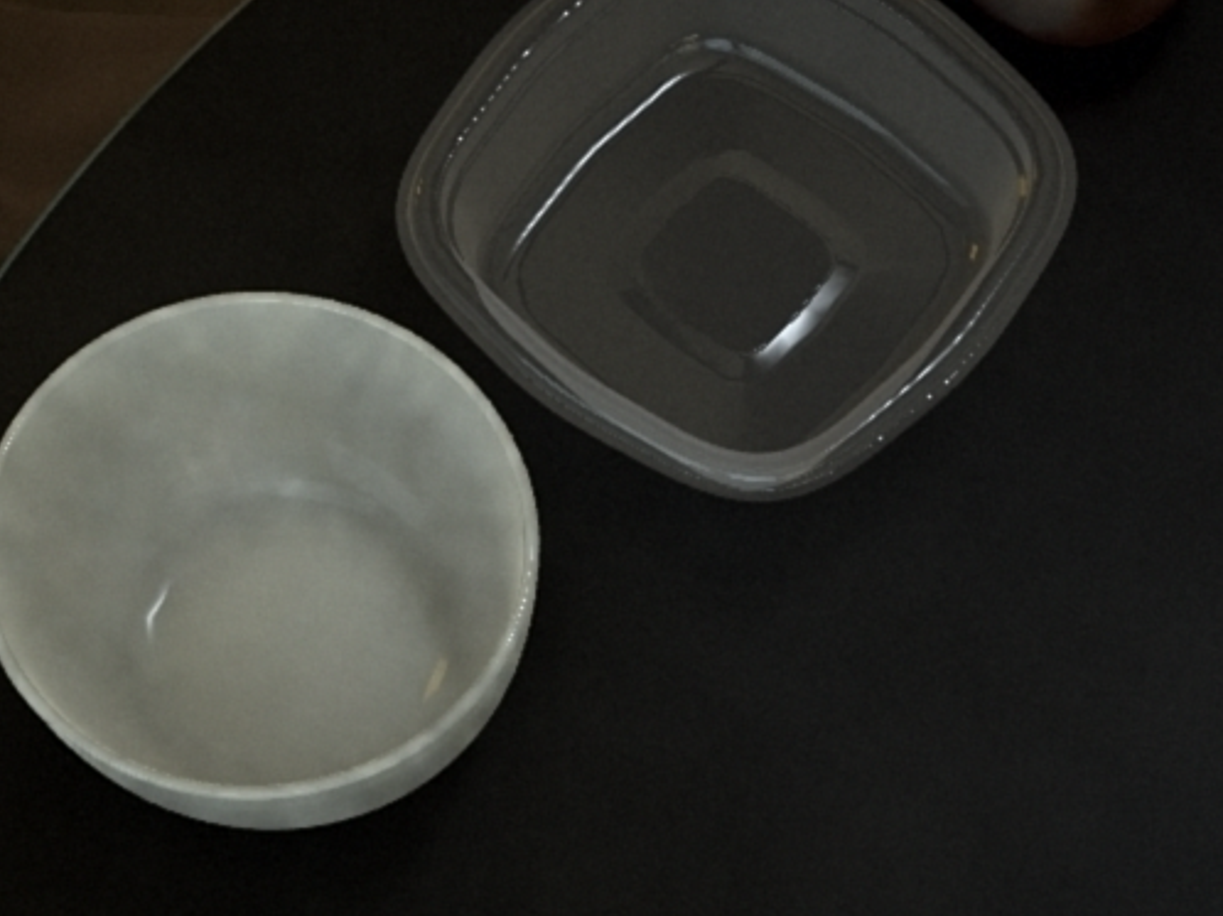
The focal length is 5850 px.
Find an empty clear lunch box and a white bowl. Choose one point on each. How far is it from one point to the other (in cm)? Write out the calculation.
Empty clear lunch box: pixel (858, 197), depth ≈ 178.7 cm
White bowl: pixel (197, 526), depth ≈ 173.4 cm
Offset in the image plane ≈ 22.3 cm
Depth offset = 178.7 - 173.4 = 5.3 cm
Straight-line distance = √(offset in the image plane² + depth offset²) = √(22.3² + 5.3²) = 22.9 cm
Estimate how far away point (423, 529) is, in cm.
172.7
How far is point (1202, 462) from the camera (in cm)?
174.9
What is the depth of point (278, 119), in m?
1.804
